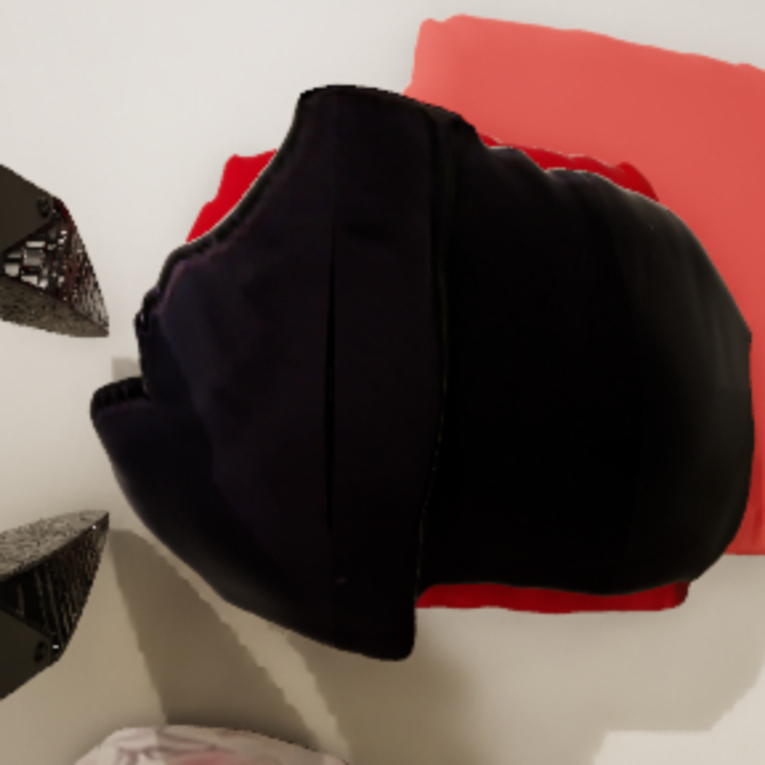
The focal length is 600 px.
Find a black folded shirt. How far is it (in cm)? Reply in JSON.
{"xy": [553, 349], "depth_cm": 14.8}
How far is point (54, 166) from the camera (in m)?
0.203
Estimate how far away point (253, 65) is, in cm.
21.4
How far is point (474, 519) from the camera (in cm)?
14.4
